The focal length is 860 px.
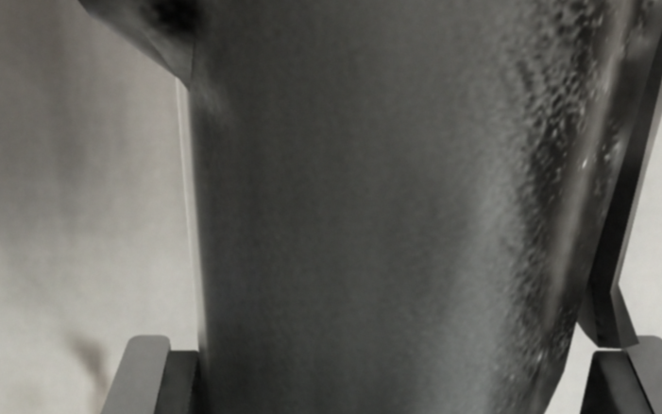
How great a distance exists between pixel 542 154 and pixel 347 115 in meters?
0.014

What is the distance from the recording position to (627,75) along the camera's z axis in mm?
67

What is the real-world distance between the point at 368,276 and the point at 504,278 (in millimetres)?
11

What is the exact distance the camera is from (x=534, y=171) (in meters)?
0.062

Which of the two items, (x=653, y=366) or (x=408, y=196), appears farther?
(x=653, y=366)

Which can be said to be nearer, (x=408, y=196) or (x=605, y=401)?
(x=408, y=196)

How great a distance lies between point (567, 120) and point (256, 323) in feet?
0.095

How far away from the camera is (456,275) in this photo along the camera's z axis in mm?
64

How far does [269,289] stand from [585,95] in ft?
0.091

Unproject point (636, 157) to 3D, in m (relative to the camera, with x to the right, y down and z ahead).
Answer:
(0.026, -0.004, 0.074)

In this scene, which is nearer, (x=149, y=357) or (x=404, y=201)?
(x=404, y=201)

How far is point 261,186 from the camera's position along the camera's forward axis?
63 mm

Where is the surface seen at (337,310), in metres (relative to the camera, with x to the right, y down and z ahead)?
(0.001, 0.008, 0.066)

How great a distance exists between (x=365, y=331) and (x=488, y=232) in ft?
0.040

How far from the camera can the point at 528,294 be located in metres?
0.068

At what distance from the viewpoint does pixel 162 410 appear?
0.268ft

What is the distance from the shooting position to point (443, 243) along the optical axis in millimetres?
62

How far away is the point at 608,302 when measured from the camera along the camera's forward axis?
0.267 feet

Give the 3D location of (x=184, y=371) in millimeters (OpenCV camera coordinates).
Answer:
(-15, 17, 86)

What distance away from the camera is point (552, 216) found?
6.5 centimetres
